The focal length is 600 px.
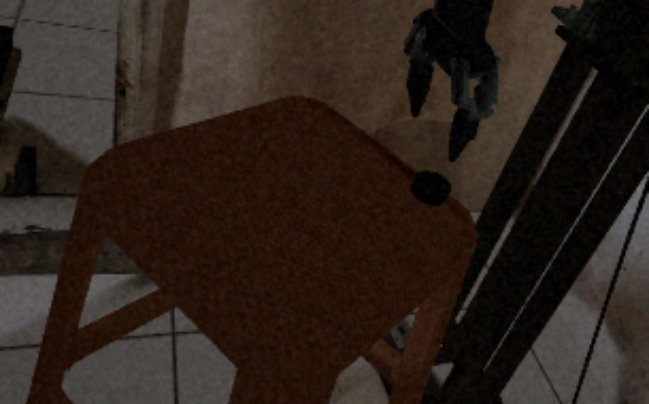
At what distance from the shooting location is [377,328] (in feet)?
1.695

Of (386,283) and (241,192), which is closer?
(386,283)

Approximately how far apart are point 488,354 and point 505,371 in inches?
3.40

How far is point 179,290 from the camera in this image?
1.685 feet

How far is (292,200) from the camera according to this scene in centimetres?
57.8

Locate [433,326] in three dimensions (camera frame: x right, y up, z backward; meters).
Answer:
(0.140, -0.157, -0.765)

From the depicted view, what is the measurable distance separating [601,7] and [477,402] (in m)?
0.682

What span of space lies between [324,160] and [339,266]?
0.147 metres

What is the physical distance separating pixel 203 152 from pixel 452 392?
569mm

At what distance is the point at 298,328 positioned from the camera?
47.5cm

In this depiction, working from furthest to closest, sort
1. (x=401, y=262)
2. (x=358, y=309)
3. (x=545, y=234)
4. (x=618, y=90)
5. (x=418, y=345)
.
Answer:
(x=418, y=345) → (x=545, y=234) → (x=618, y=90) → (x=401, y=262) → (x=358, y=309)

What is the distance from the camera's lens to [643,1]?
21.79 inches

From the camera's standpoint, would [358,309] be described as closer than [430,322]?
Yes

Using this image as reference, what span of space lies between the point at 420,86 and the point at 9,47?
1127 mm

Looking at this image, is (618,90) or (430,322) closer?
(618,90)

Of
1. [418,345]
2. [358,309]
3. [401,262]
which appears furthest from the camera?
[418,345]

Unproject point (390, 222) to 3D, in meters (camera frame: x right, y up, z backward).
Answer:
(0.066, -0.020, -0.587)

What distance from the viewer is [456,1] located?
17.86 inches

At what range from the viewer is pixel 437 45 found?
0.510 metres

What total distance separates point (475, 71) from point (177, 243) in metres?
0.276

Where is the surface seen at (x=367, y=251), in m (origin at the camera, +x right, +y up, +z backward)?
(0.041, -0.045, -0.549)

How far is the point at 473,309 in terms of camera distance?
1004 mm

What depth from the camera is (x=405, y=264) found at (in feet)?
1.798
